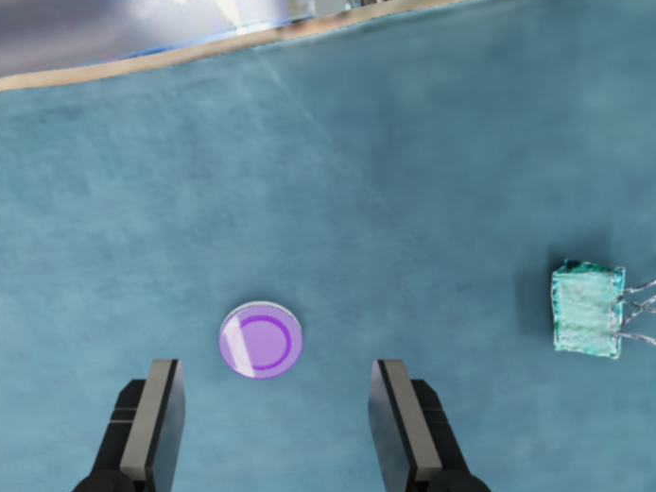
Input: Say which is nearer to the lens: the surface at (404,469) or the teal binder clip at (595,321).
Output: the surface at (404,469)
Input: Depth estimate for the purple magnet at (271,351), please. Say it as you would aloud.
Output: nineteen centimetres
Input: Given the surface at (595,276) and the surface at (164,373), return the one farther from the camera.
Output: the surface at (595,276)
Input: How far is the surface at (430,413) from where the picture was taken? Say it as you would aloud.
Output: thirteen centimetres
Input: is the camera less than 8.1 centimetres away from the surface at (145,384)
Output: no
